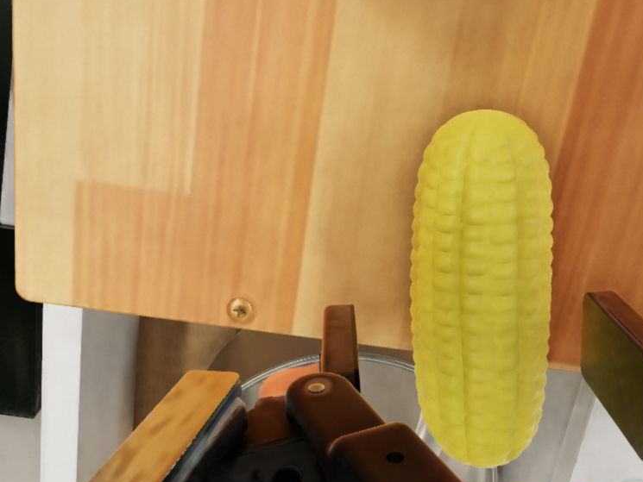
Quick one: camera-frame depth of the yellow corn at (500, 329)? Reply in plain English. 0.159 m, roughly.
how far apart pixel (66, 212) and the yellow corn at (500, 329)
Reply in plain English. 0.113 m
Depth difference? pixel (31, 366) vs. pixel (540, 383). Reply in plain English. Depth difference is 0.637 m.
